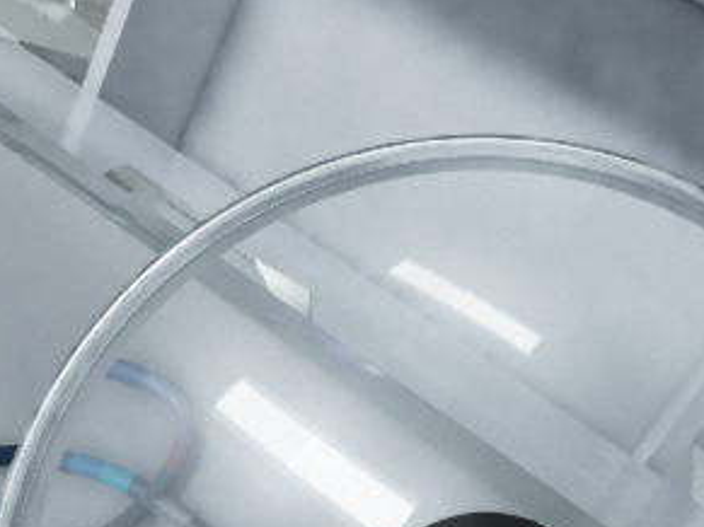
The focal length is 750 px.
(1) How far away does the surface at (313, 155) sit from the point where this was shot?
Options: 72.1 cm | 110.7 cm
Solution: 72.1 cm
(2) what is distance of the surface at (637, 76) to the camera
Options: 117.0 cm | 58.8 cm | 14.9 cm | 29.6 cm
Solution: 58.8 cm
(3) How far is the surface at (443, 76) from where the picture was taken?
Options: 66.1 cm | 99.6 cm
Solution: 66.1 cm
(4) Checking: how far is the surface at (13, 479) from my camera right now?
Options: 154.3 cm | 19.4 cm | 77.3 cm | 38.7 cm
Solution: 19.4 cm
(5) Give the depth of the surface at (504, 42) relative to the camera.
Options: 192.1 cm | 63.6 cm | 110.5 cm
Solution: 63.6 cm
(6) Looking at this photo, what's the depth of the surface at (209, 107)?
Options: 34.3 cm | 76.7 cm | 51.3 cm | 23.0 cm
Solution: 76.7 cm
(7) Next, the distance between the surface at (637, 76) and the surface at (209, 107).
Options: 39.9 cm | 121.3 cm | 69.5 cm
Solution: 39.9 cm
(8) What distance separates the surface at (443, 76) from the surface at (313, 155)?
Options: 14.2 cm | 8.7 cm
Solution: 14.2 cm
